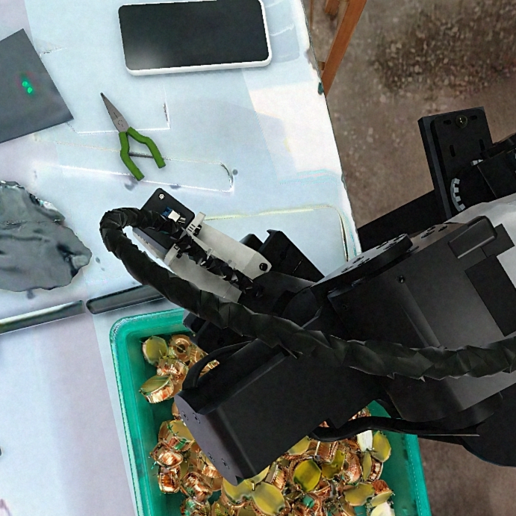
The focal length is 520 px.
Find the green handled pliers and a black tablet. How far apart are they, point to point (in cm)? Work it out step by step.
Green handled pliers: pixel (160, 163), depth ≈ 58.1 cm
Black tablet: pixel (174, 30), depth ≈ 59.1 cm
Offset in the image plane ≈ 15.3 cm
Depth offset = 59.1 - 58.1 = 1.0 cm
Total distance = sqrt(offset in the image plane^2 + depth offset^2) = sqrt(15.3^2 + 1.0^2) = 15.3 cm
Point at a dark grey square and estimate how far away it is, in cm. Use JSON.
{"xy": [22, 84], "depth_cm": 56.5}
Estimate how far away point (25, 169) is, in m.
0.566
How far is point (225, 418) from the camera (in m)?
0.236
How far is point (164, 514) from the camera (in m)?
0.545
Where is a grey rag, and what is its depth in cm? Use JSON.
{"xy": [46, 256], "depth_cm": 53.9}
